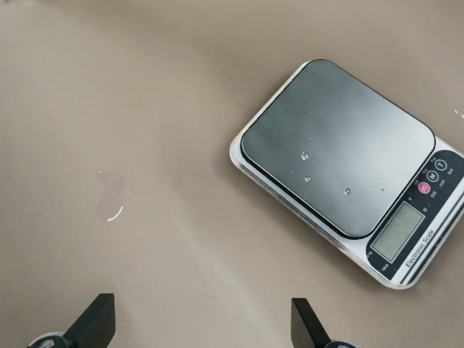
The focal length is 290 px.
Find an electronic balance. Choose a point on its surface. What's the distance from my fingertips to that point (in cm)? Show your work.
Where the fingertips would meet: at (204, 302), depth ≈ 15.5 cm
Electronic balance: at (354, 175), depth ≈ 26.1 cm
Forward = object depth - fingertip depth = 26.1 - 15.5 = 10.6 cm
Right of the fingertips ≈ 13.3 cm
Down from the fingertips ≈ -7.1 cm
Total distance = sqrt(forward^2 + right^2 + down^2) = sqrt(10.6^2 + 13.3^2 + (-7.1)^2) = 18.4 cm
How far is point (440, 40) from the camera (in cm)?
33.1
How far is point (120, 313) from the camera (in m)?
0.27
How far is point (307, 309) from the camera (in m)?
0.13
